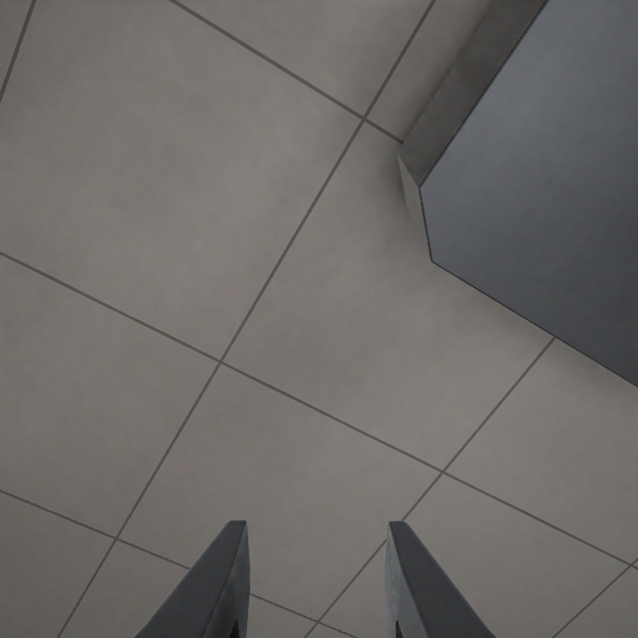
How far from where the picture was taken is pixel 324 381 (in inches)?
41.68

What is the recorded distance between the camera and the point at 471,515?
3.875ft

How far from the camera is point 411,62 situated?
84.8 centimetres

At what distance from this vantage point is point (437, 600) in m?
0.077

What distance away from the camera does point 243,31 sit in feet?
2.731

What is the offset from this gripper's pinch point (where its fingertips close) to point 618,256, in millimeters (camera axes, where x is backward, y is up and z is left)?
(-599, 109, -337)

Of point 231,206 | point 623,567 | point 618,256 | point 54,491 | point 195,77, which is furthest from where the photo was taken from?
point 623,567

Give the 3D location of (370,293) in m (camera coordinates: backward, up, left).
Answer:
(-0.991, 0.040, -0.081)

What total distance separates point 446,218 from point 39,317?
0.681 meters

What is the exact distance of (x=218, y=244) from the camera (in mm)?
958

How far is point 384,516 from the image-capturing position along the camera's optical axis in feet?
3.881

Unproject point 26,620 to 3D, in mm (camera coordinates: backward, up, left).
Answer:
(-1304, -627, 609)

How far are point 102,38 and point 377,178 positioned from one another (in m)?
0.419

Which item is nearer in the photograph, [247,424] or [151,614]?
[247,424]

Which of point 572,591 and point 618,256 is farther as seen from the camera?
point 572,591

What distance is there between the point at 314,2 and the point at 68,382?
0.711 meters

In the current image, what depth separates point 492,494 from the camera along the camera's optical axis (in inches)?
45.67

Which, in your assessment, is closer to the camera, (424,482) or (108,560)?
(424,482)

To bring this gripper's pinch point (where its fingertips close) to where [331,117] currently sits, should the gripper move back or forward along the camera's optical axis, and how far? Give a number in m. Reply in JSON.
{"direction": "forward", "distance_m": 0.772}

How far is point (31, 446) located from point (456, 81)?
0.924 metres

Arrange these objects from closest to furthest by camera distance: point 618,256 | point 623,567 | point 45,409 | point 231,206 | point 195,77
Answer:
point 618,256
point 195,77
point 231,206
point 45,409
point 623,567

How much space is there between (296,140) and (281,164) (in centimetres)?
4.1

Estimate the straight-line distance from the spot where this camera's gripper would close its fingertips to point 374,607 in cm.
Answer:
130.6

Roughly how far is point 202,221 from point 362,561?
734 mm

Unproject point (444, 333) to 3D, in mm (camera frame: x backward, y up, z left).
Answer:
(-1020, -24, -204)

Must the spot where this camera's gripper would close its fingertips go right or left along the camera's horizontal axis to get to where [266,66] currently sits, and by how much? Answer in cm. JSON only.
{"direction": "left", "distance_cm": 7.1}

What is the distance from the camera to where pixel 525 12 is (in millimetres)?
640
